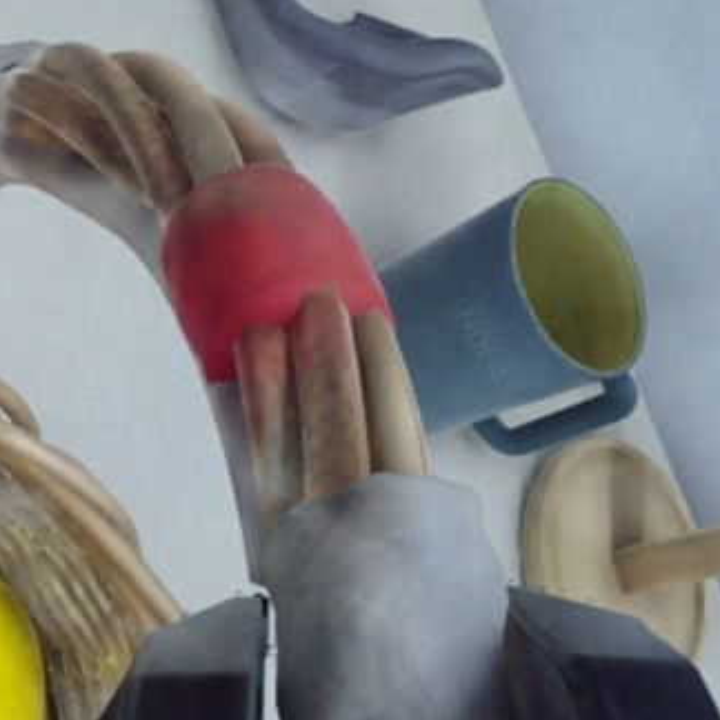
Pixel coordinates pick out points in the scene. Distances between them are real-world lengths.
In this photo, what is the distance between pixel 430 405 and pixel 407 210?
11.3 cm

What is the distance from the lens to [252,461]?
0.285 feet

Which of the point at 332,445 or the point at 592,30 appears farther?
the point at 592,30

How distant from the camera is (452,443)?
533mm

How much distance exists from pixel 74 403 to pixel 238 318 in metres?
0.333

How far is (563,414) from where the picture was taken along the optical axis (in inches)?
19.65

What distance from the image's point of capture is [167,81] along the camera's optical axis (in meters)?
0.108

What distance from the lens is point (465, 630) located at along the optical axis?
0.247ft

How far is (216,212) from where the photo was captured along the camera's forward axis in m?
0.093

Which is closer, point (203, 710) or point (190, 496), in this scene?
point (203, 710)

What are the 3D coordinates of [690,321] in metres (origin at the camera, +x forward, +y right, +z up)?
(0.618, 0.165, 0.019)

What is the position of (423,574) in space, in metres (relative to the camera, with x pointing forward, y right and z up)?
(0.075, 0.004, -0.013)

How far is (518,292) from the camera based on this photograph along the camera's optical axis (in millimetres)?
436

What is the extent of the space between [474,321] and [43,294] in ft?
0.516

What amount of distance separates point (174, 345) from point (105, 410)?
1.66 inches

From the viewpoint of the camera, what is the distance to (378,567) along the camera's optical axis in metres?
0.075

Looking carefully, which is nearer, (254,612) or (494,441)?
(254,612)
